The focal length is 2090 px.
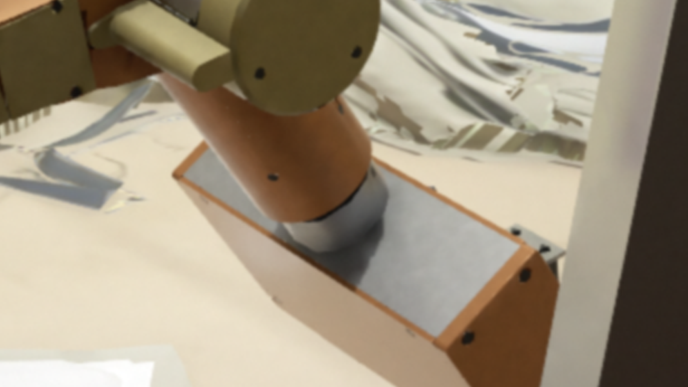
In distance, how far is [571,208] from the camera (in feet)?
3.748

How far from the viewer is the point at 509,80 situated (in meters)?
1.231

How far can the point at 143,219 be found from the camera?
103.8 centimetres

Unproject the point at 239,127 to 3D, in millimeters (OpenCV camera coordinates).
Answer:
(-32, -20, 636)

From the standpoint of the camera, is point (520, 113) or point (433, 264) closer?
point (433, 264)

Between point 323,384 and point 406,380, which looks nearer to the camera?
point 406,380

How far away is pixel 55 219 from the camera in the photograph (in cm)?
102.2

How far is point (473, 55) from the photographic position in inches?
48.79

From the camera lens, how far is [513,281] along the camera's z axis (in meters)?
0.642

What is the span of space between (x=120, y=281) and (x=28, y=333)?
0.077 m

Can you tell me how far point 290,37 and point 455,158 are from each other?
0.659m

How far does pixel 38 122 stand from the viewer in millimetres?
1154

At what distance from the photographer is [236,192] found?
0.724 m

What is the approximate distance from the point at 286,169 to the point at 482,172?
0.538 meters

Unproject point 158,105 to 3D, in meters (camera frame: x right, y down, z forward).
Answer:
(-0.108, -0.051, 1.211)

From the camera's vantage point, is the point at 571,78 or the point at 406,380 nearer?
the point at 406,380

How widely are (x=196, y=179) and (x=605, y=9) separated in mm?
687

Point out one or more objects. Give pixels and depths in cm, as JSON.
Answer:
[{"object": "bent navy strip", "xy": [78, 181], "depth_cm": 106.3}]
